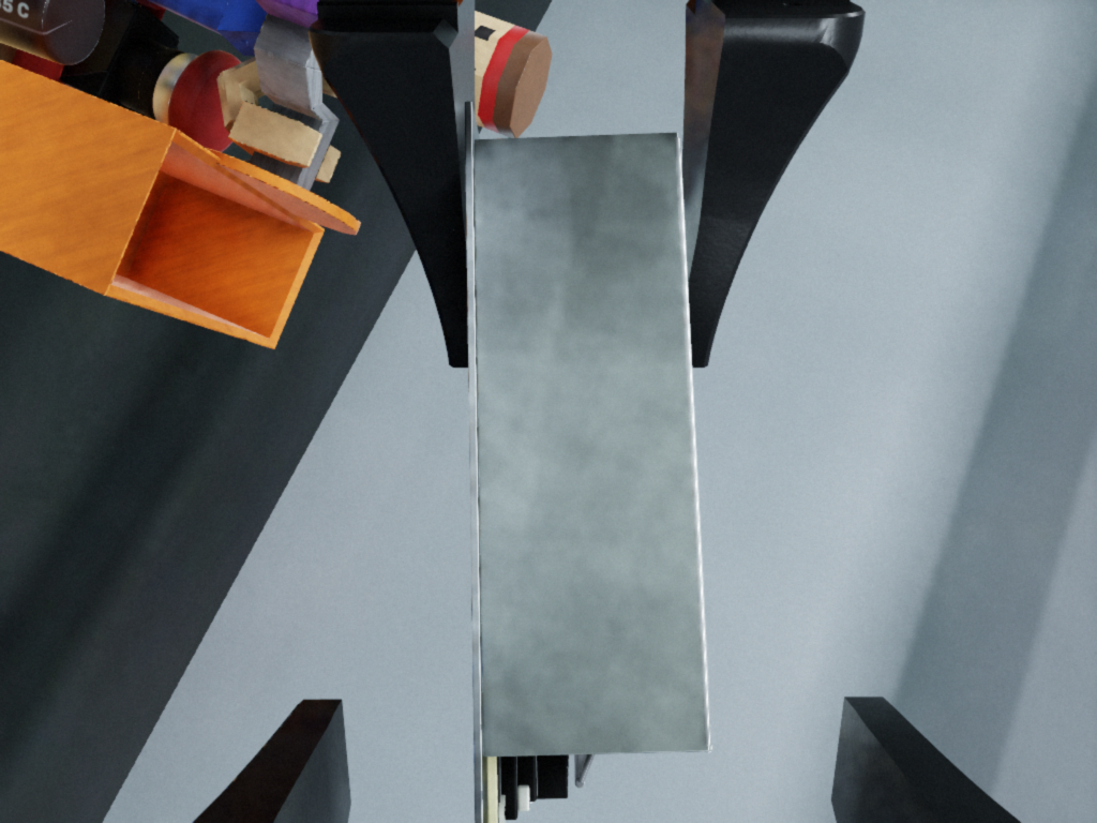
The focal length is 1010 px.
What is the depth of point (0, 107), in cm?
28.1
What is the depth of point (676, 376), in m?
0.17
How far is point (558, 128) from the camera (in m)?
0.94
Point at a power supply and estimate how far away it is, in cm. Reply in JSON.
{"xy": [552, 406], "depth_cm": 17.4}
